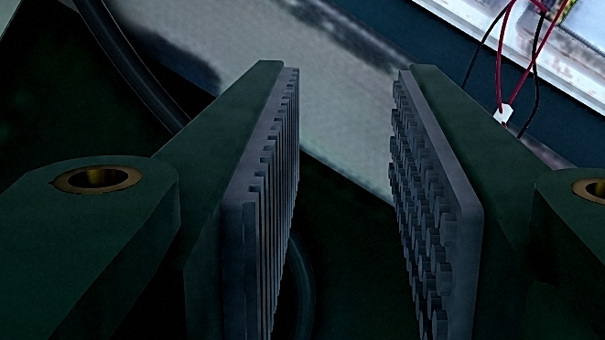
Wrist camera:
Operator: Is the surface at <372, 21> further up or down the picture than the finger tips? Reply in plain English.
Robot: In the picture, the surface at <372, 21> appears further up.
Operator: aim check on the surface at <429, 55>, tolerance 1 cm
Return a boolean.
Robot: False
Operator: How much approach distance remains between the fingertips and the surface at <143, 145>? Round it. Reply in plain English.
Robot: For the fingertips to be even with the surface at <143, 145>, the arm must advance 9 cm.
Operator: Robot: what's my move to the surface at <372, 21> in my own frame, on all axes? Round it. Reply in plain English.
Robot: The fingertips will meet the surface at <372, 21> after a gripper-frame move of 1 cm right, 1 cm up and 8 cm forward.
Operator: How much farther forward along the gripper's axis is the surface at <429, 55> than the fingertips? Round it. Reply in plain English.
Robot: The forward offset of the surface at <429, 55> from the gripper's fingertips along the approach axis is 8 cm.
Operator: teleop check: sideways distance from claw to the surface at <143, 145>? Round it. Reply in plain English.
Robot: With respect to the gripper tips, the lateral displacement of the surface at <143, 145> is 7 cm left.
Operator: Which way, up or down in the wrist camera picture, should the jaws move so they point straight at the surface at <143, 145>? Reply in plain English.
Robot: In the camera picture, the vertical way to aim at the surface at <143, 145> is down.
